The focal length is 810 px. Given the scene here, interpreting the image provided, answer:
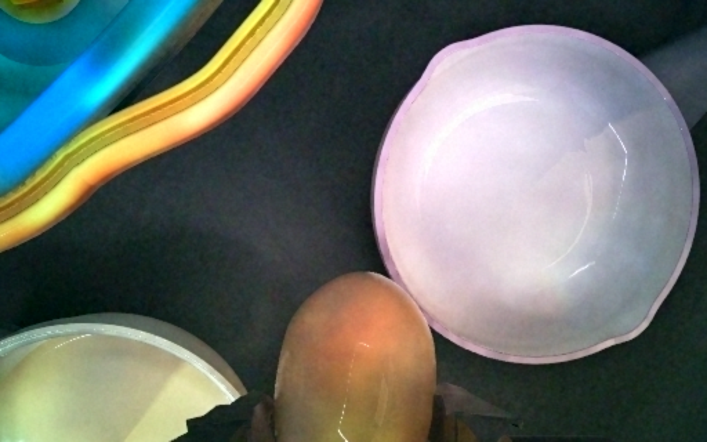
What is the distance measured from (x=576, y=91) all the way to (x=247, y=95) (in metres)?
0.167

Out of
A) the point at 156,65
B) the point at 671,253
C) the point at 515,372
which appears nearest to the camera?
the point at 156,65

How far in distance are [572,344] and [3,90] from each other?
0.216 meters

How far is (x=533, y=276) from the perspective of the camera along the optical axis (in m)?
0.308

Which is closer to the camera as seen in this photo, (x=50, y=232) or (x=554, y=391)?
(x=50, y=232)

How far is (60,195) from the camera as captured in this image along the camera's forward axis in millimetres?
168

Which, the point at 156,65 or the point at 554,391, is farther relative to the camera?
the point at 554,391

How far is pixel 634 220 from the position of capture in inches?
12.04

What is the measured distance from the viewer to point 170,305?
29.8 cm

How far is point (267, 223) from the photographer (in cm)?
29.9

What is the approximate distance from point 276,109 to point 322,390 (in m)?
0.135

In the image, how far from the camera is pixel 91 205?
29.2 centimetres

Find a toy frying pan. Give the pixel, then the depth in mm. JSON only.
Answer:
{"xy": [562, 256], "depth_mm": 308}

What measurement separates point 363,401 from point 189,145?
0.463 ft

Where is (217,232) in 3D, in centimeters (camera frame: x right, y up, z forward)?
(-5.0, -0.4, 29.8)

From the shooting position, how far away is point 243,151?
296 mm

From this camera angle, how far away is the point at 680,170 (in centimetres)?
28.9

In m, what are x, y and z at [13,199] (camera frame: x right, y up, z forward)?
(-0.071, 0.004, 0.169)
